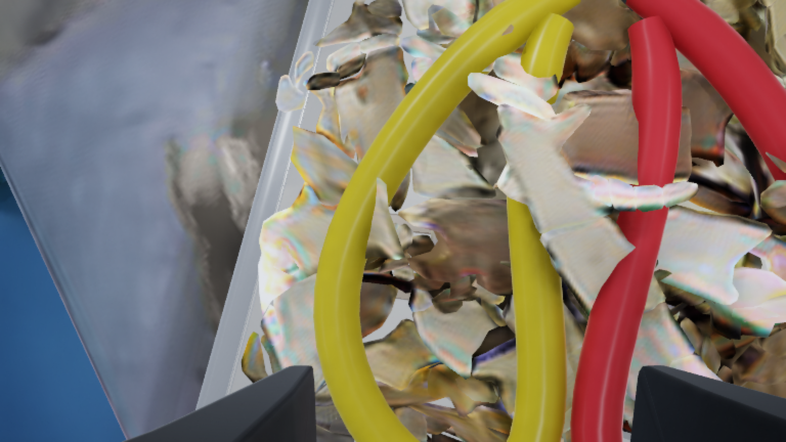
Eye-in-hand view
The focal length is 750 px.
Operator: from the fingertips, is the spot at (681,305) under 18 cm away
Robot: Yes
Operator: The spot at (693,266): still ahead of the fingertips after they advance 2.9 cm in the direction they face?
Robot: Yes
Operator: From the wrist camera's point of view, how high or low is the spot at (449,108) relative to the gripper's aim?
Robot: 2.1 cm up
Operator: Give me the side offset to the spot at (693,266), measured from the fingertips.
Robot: 5.2 cm right
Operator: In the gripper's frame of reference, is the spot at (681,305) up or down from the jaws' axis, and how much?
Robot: 2.0 cm down
